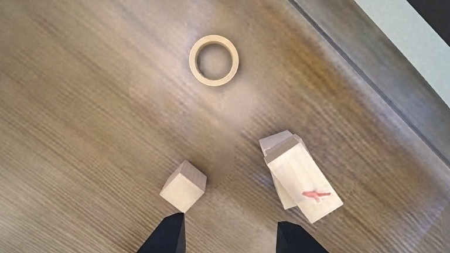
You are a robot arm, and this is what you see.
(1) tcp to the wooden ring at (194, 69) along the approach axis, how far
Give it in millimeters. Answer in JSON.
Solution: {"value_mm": 83}
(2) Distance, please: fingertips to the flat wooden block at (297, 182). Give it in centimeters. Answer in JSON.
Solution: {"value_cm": 6.2}
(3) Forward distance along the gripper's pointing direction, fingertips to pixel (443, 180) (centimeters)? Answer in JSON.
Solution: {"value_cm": 9.6}
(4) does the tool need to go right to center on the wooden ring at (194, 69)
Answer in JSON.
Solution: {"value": false}
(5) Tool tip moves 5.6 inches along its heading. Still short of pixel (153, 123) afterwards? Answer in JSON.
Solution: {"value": false}
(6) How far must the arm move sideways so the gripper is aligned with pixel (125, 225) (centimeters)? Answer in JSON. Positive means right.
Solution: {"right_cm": -11.0}
